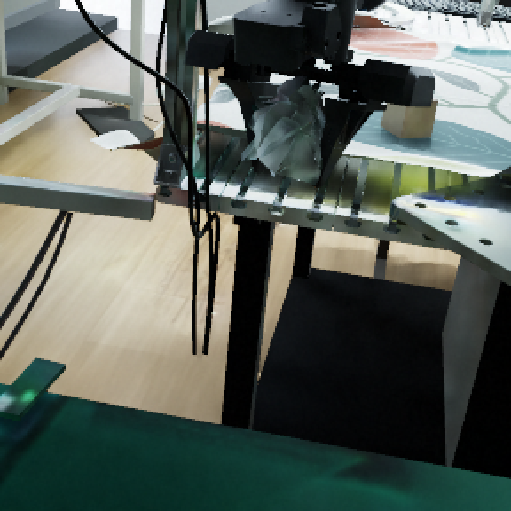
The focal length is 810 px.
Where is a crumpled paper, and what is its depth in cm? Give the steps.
Location: (288, 137)
Opposite edges: (278, 175), (300, 76)
Size in the image = √((300 − 278)² + (175 − 76)²) = 101 px
Physical size ≈ 7.6 cm
Depth = focal length × physical size / size in the image = 810 × 7.6 / 101 = 61.0 cm
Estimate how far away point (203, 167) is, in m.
0.897
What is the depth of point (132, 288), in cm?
206.9
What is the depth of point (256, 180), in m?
0.882
